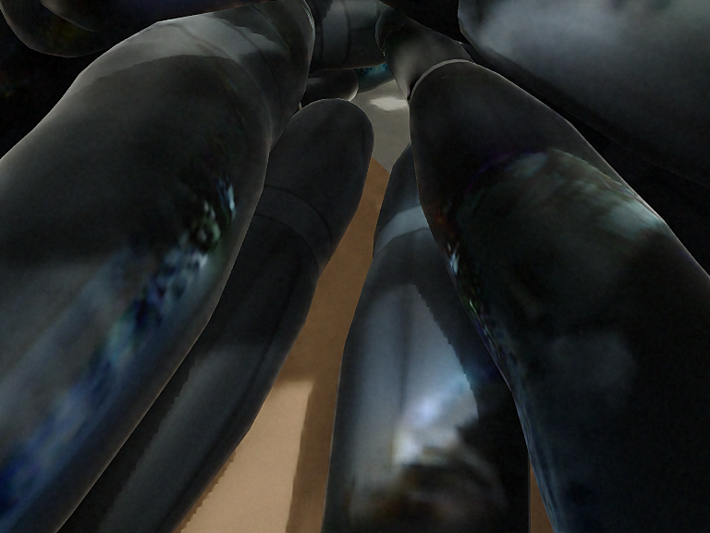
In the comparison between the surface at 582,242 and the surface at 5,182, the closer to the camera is the surface at 5,182.
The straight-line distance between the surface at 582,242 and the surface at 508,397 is 0.044 metres.
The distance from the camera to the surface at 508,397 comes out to 0.128 metres.
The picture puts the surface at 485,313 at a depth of 0.123 metres.
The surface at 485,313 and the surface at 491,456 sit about 0.032 metres from each other.
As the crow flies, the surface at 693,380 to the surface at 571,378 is 0.020 metres.
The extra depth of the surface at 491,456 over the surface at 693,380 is 0.030 metres.
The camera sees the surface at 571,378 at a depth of 0.096 metres.
